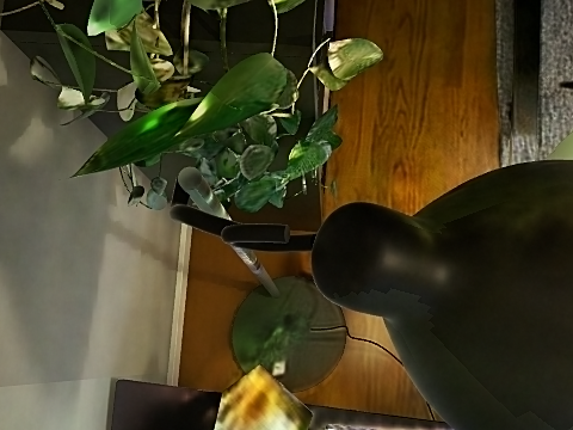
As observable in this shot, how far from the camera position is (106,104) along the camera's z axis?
1.284 metres

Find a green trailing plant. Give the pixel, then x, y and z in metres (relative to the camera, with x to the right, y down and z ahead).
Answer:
(247,92), at (-0.043, -0.137, 0.898)

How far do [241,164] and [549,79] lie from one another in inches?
66.30

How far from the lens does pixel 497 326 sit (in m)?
0.670

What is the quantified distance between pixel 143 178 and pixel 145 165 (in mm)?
613

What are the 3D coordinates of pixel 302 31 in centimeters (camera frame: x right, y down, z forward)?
(2.0, -22.4, 98.2)

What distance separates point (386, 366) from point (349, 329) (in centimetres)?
15.1

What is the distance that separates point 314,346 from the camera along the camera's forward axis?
2.331 metres

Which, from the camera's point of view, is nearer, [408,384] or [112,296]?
[112,296]

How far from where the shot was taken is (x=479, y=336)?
2.215 ft

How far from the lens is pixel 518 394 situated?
0.685 m

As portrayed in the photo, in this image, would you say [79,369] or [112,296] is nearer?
[79,369]

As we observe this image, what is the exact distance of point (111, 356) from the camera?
1671mm

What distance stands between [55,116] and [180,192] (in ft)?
1.646

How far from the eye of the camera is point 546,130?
95.62 inches

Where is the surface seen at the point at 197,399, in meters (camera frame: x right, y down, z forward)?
(-0.182, 0.377, 1.643)

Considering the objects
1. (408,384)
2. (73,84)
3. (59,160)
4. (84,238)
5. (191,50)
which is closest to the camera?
(191,50)

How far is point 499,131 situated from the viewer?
2437mm
